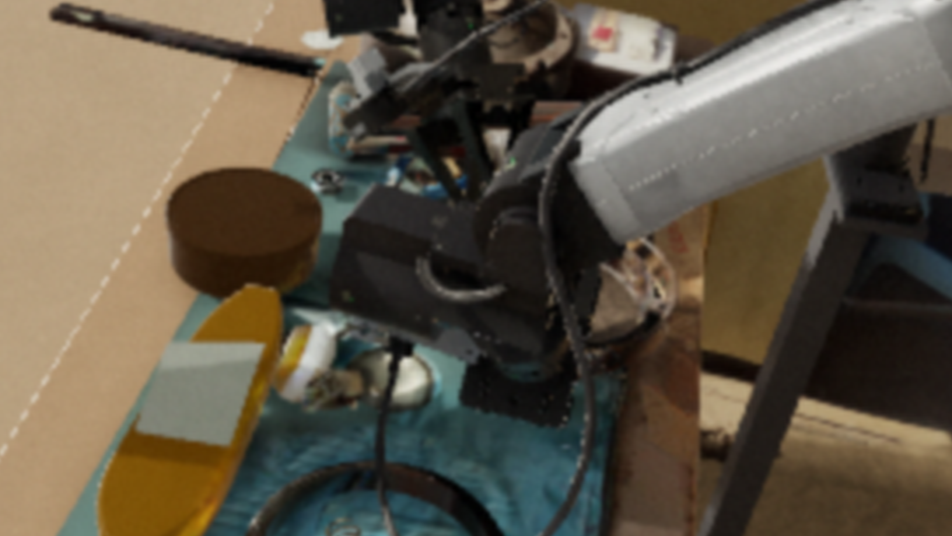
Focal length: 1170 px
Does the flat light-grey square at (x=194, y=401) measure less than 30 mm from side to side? no
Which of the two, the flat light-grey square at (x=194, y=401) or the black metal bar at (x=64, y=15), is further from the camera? The black metal bar is the more distant one.
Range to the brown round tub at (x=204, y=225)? Looks like 855 mm.
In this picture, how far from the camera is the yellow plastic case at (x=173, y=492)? Roughly 676 mm.
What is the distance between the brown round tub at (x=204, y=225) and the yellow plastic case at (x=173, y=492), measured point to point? approx 242 mm
